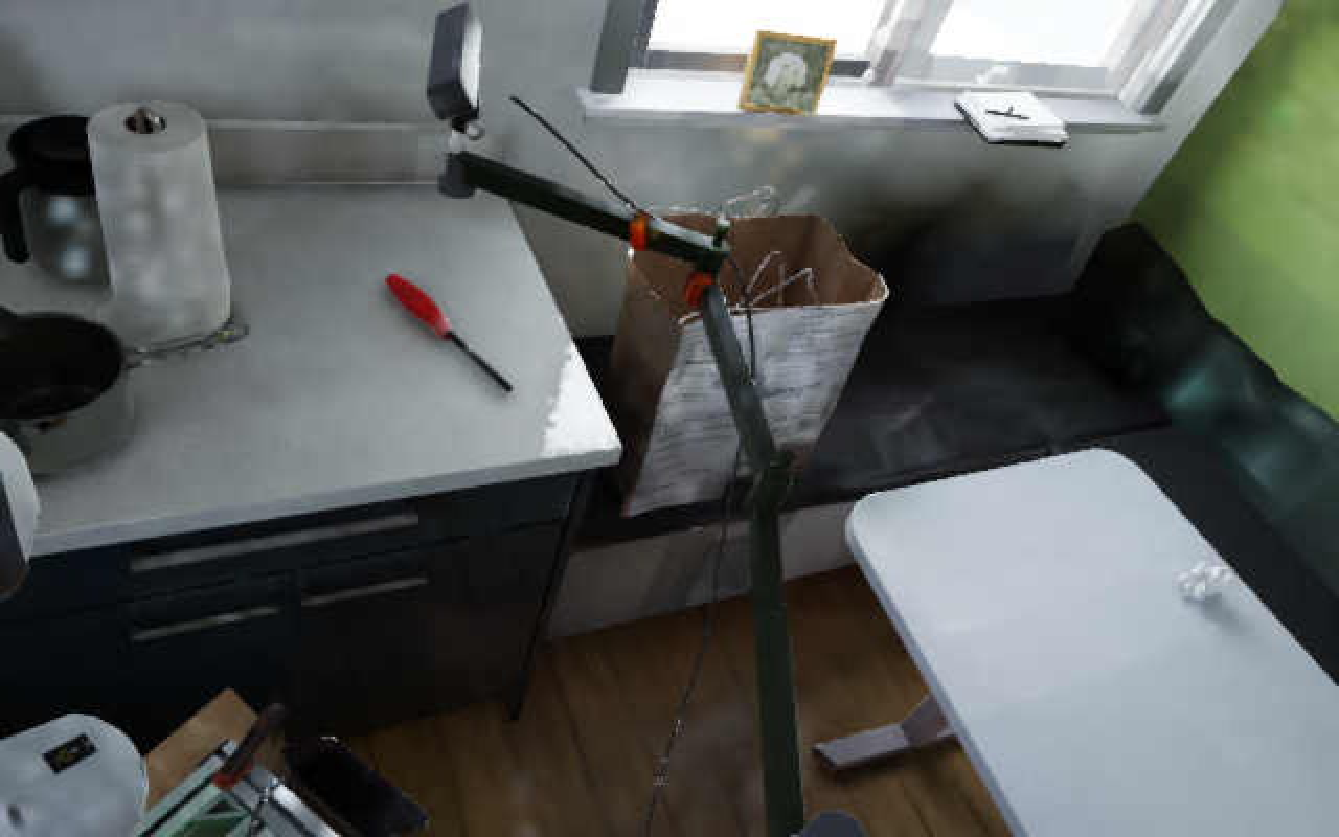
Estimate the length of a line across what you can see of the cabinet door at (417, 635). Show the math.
Actual size ~ 40.0 cm
Endpoints: (293, 659), (539, 612)
Size in pixels = sqrt((539 - 293)**2 + (659 - 612)**2) = 250 px
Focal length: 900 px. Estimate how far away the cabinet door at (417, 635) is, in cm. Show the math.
Depth = focal length * actual size / size in pixels = 900 * 40.0 / 250 = 144.0 cm
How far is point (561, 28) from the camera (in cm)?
147.9
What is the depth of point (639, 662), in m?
2.074
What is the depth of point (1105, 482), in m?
1.768
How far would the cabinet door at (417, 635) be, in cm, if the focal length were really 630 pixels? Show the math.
Depth = focal length * actual size / size in pixels = 630 * 40.0 / 250 = 100.8 cm
